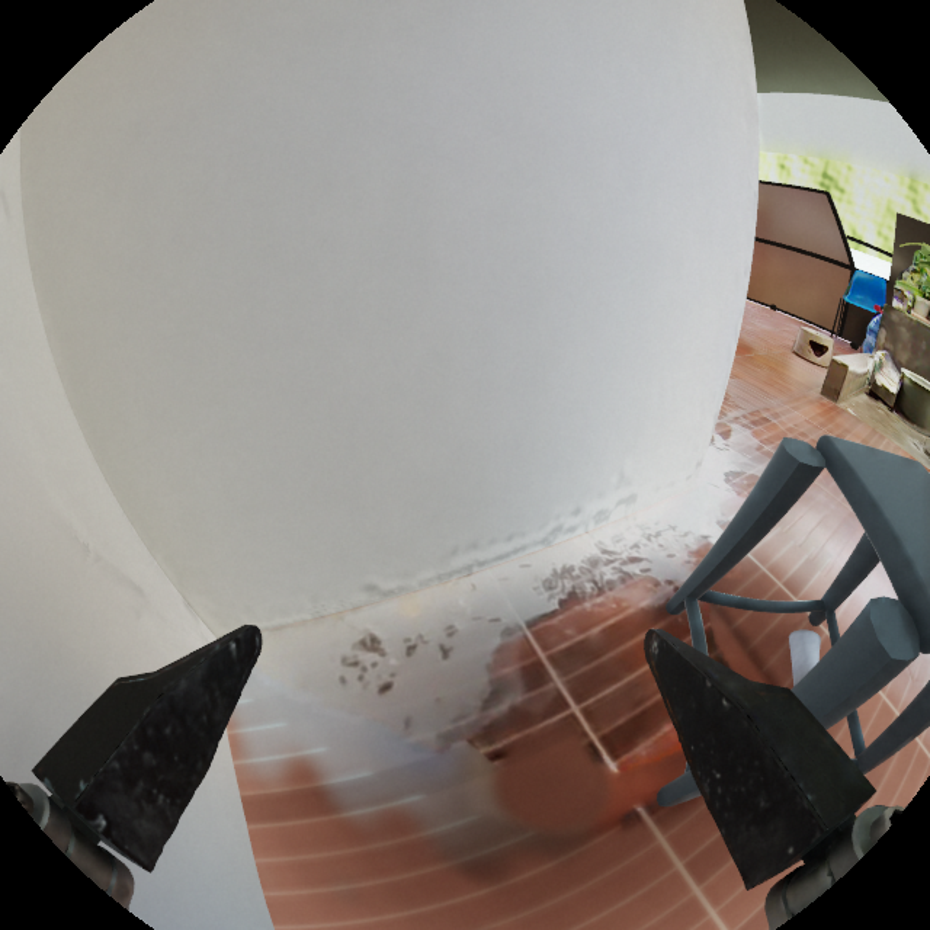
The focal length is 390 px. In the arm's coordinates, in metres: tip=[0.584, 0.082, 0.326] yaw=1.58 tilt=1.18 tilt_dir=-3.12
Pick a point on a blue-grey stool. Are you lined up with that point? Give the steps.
Blue-grey stool: at (879, 486)
Going straight down, the gripper lands at: (471, 795)
Offset right in the image ≈ 0.342 m
Offset up in the image ≈ 0.096 m
Image right, in the arm's axes = (cos(yaw), sin(yaw)) = (cos(1.58), sin(1.58)) = (-0.009, 1.000)
Image up, in the arm's axes = (-sin(yaw), cos(yaw)) = (-1.000, -0.009)
Move = offset right × image right + offset up × image up = 0.342 × (-0.009, 1.000) + 0.096 × (-1.000, -0.009) = (-0.099, 0.341) m
Target = tip + move = (0.584, 0.082) + (-0.099, 0.341) = (0.485, 0.423) m
Length of the move = √((-0.099)² + 0.341²) = 0.355 m
Lined up (within 0.02 m)? 0.355 ≥ 0.02, so no
